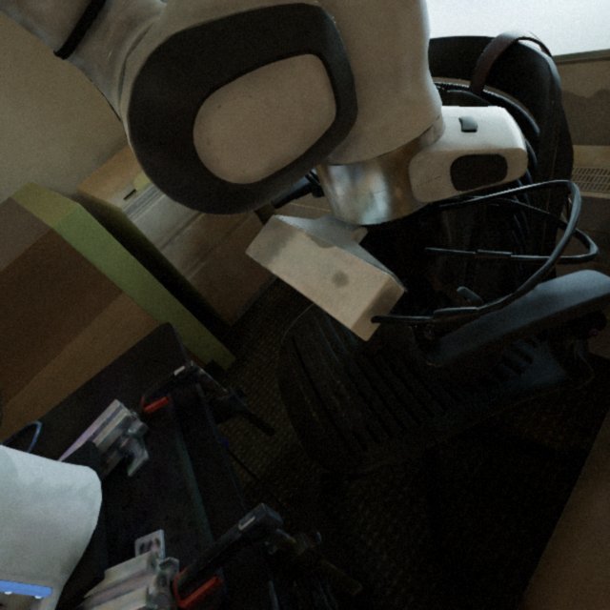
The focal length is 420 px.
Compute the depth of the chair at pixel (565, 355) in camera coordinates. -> About 54.7 cm.
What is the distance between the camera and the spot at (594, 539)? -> About 52.7 cm.
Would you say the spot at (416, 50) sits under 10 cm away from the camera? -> No.
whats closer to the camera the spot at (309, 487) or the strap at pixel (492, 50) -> The strap at pixel (492, 50).
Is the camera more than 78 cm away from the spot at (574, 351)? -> No.
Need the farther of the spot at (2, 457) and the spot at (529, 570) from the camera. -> The spot at (529, 570).
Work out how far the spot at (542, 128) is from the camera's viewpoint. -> About 42.6 cm.
